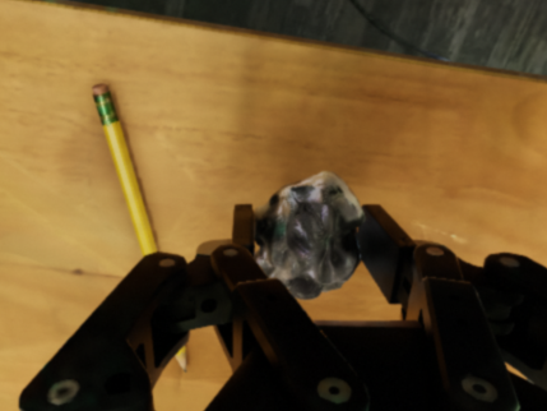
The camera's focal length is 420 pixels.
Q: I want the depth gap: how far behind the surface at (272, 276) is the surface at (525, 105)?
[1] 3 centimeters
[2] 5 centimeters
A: [2]
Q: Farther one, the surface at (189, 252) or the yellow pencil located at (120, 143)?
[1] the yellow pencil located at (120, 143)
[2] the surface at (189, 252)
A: [2]
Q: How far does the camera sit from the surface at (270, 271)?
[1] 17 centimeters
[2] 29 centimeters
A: [1]
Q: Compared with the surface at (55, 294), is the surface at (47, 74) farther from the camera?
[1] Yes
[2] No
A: [2]
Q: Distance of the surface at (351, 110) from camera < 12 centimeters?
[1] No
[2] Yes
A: [1]
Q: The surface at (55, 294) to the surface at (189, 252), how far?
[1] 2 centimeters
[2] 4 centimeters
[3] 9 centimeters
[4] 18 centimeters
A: [3]
